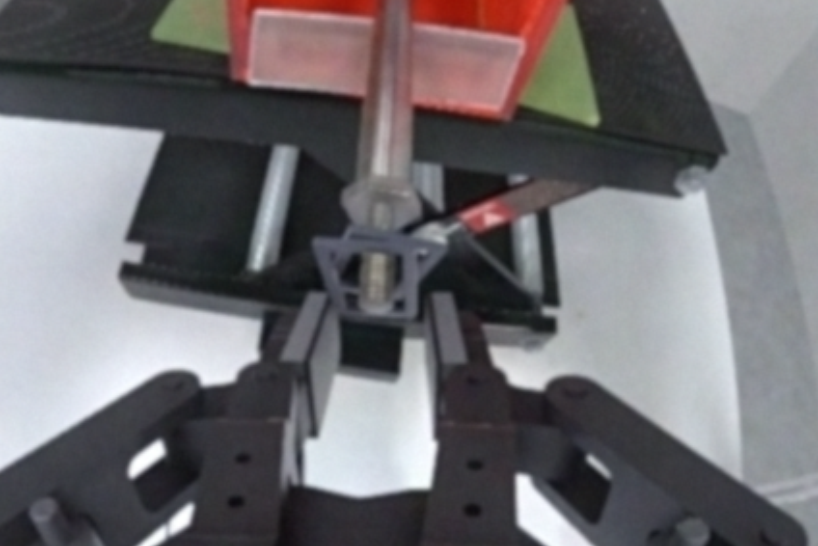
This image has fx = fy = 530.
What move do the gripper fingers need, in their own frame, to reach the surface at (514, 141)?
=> right 0.055 meters / up 0.034 meters / forward 0.110 meters
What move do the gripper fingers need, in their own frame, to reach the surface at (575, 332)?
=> right 0.167 meters / down 0.179 meters / forward 0.303 meters
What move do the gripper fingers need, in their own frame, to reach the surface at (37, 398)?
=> left 0.301 meters / down 0.183 meters / forward 0.168 meters
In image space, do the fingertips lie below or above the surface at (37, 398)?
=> above
